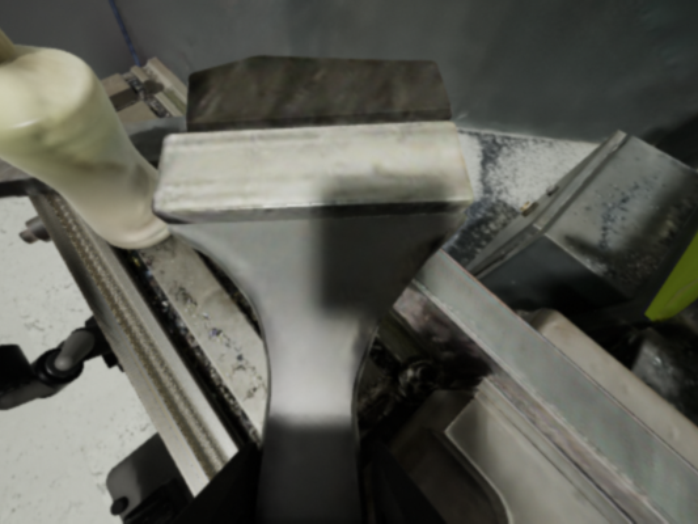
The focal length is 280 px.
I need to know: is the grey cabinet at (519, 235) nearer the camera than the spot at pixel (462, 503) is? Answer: no
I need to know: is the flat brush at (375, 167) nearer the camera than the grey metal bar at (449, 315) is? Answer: yes
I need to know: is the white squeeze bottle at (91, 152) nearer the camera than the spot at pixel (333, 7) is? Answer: yes
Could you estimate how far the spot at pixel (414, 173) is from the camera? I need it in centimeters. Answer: Estimated at 9.7 centimeters.
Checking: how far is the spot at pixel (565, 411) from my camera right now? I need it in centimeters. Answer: 13.2 centimeters.
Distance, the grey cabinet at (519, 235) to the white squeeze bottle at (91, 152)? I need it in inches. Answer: It's about 27.4 inches.
